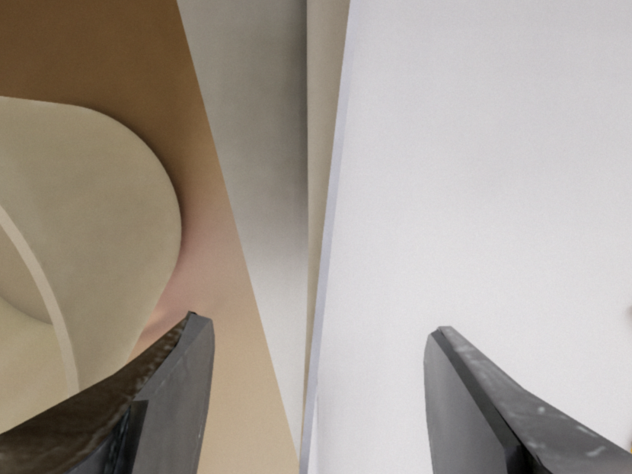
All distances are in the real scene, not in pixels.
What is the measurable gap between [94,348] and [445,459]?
313 millimetres

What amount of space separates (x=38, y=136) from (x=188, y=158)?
0.226 metres

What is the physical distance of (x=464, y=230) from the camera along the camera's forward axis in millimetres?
179

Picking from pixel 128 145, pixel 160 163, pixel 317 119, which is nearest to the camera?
pixel 317 119

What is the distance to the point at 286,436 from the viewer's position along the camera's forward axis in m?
0.747

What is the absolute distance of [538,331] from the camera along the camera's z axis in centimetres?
18.4

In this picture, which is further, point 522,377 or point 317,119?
point 522,377

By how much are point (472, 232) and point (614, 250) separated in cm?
3.5

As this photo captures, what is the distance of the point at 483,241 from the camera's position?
180 millimetres

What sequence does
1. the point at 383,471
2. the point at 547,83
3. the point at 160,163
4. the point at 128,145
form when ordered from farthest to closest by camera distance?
1. the point at 160,163
2. the point at 128,145
3. the point at 383,471
4. the point at 547,83

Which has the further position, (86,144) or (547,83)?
(86,144)

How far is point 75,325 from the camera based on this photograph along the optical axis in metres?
0.374

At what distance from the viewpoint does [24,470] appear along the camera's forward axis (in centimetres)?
7.2

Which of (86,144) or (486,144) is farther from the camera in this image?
(86,144)

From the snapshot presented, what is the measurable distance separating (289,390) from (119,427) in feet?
0.370

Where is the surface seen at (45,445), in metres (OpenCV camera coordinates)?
(-0.031, 0.024, 0.082)

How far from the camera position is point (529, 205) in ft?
0.578

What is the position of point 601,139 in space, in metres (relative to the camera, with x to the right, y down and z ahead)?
(0.068, -0.023, 0.170)

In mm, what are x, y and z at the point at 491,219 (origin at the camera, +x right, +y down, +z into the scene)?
(44, -4, 178)

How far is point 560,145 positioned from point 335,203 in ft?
0.265

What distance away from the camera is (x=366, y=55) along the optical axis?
0.170 m

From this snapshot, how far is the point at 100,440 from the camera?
84 millimetres

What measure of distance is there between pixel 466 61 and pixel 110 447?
12.2 cm
